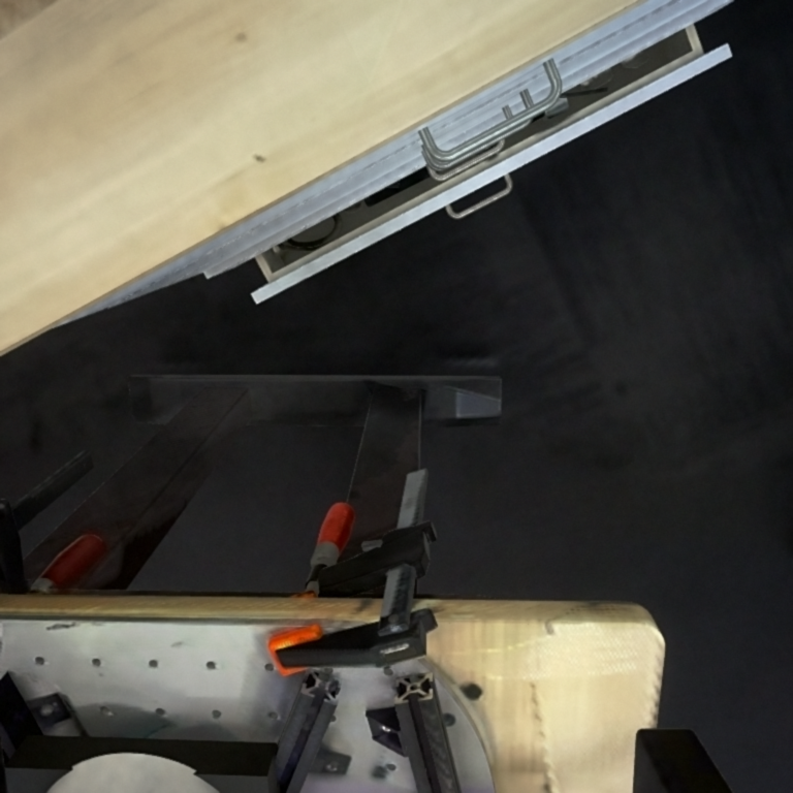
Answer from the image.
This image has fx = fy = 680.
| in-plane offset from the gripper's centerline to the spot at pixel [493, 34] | 6.5 cm to the right, 20.6 cm up. |
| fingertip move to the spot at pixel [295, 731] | 5.5 cm to the left, 21.9 cm down, 30.2 cm forward. |
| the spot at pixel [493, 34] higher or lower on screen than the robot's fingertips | Higher. |
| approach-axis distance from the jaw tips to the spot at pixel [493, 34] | 31.7 cm. |
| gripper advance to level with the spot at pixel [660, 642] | 31.8 cm. |
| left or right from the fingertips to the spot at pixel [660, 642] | Right. |
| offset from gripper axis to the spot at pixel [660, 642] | 18.4 cm to the right, 16.6 cm down. |
